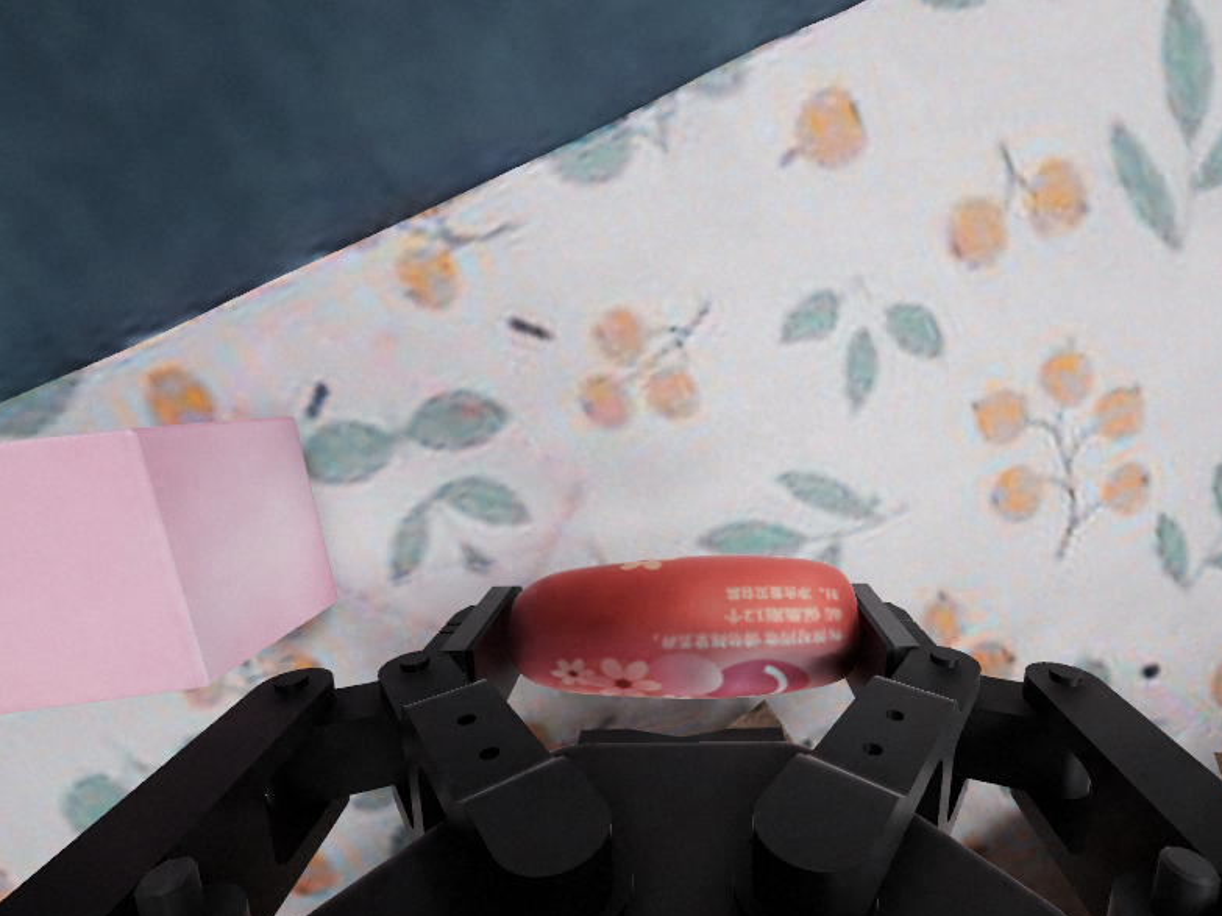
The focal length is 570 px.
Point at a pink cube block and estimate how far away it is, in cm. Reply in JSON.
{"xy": [7, 604], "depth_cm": 14.5}
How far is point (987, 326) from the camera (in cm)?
20.2
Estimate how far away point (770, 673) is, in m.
0.126
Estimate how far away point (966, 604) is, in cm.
22.0
